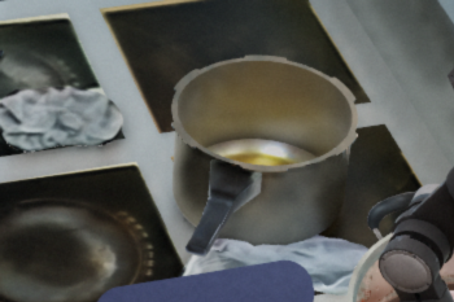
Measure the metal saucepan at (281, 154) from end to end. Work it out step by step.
Real span ~ 21.8 cm
Edge pixels: (174, 157), (350, 153)
Apparent span = sqrt((350 - 174)**2 + (157 - 153)**2) = 176 px
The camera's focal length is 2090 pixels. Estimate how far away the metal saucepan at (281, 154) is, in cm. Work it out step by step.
Distance from the camera = focal length * real span / apparent span = 2090 * 21.8 / 176 = 258.9 cm
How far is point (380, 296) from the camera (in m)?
2.426
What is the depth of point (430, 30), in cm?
276.7
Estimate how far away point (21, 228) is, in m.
2.594
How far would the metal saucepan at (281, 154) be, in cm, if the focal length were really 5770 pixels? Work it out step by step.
Distance from the camera = focal length * real span / apparent span = 5770 * 21.8 / 176 = 714.7 cm
